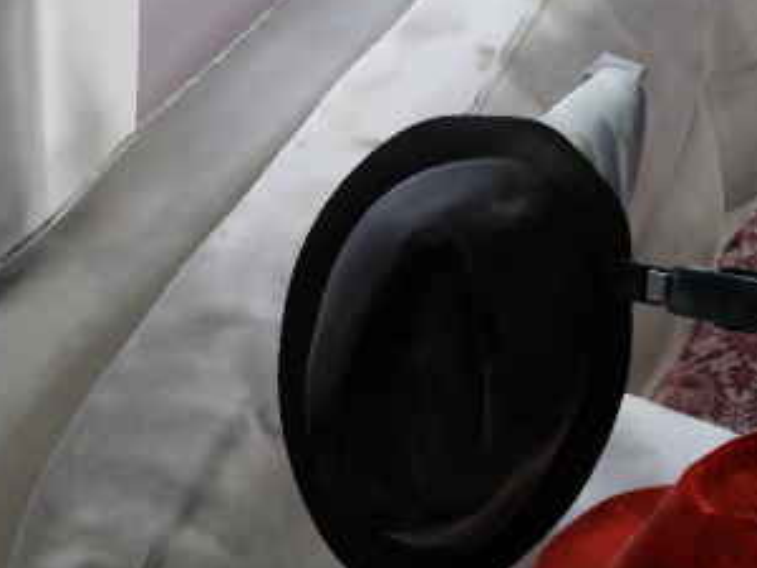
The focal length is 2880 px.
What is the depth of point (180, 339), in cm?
177.4
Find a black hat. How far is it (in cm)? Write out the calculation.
Pixel: (397, 440)
Opposite edges: (278, 357), (630, 357)
Apparent span = 630 - 278 = 352 px
Physical span ≈ 20.7 cm
Distance from the camera = focal length · physical span / apparent span = 2880 · 20.7 / 352 = 169.4 cm
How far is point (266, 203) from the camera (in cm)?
189.5
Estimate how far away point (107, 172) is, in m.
2.023
